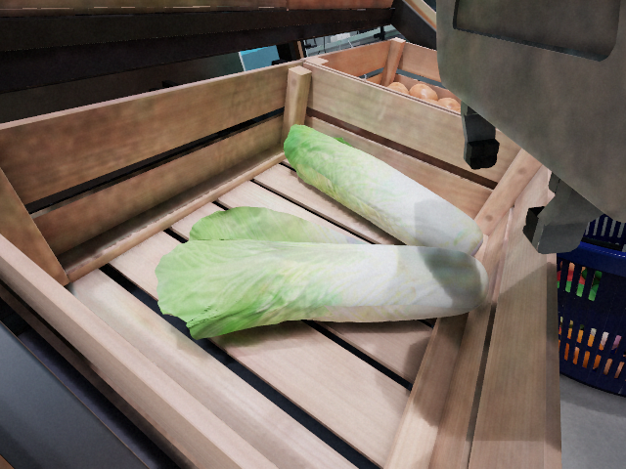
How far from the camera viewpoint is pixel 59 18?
23.8 cm

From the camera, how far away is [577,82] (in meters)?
0.094

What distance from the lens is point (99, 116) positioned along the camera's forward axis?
0.268 meters

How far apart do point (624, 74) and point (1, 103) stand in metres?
0.755

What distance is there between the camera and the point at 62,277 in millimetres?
281

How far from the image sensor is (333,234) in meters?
0.316

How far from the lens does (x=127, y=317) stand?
0.906ft

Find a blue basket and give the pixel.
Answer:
[605, 312]

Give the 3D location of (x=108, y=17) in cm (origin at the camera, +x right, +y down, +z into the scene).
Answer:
(-17.3, -18.4, 26.3)

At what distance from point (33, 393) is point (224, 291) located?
0.120m

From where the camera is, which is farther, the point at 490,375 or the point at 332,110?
the point at 332,110

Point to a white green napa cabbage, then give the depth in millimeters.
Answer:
[255,277], 244 millimeters

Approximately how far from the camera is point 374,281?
0.858ft

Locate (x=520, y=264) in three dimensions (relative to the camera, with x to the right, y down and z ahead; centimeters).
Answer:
(16.8, 2.4, 24.8)

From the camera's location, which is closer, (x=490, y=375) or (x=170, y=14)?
(x=490, y=375)

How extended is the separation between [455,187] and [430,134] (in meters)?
0.085

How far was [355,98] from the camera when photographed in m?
0.456

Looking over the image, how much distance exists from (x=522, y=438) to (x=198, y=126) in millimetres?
388
